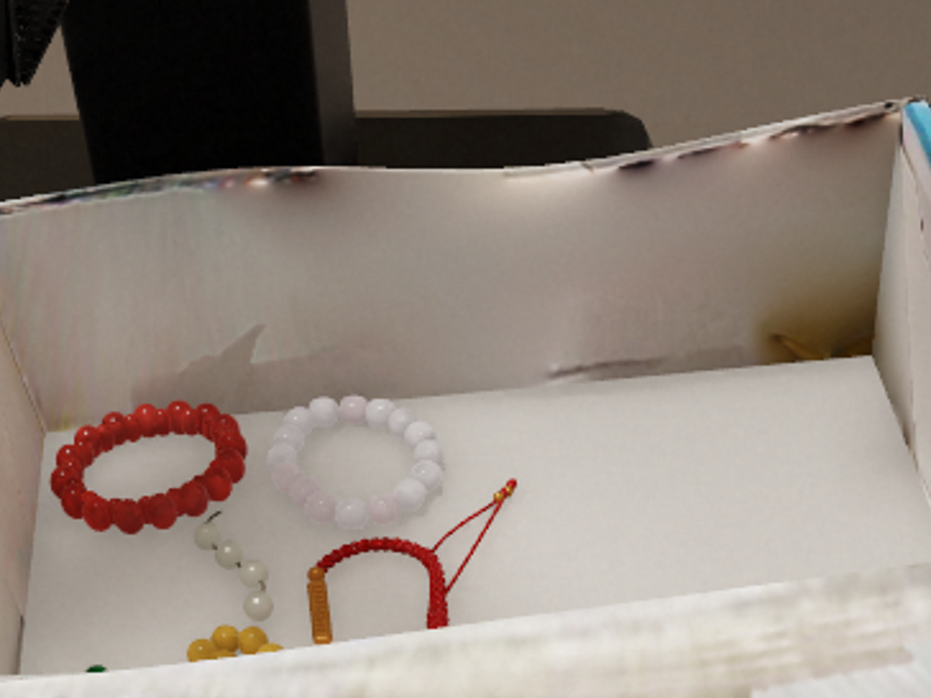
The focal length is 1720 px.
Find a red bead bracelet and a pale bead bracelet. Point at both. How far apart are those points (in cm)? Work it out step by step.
Red bead bracelet: pixel (111, 428), depth ≈ 71.4 cm
Pale bead bracelet: pixel (423, 443), depth ≈ 67.8 cm
Offset across the image ≈ 12.6 cm
Depth offset = 71.4 − 67.8 = 3.6 cm
Total distance = √(offset across the image² + depth offset²) = √(12.6² + 3.6²) = 13.1 cm
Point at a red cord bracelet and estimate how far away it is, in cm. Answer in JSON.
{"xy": [318, 635], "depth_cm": 62.1}
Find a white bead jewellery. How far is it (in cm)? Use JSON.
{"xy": [262, 602], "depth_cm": 63.1}
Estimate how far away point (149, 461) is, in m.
0.712
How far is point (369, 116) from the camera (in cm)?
138.0
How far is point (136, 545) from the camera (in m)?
0.677
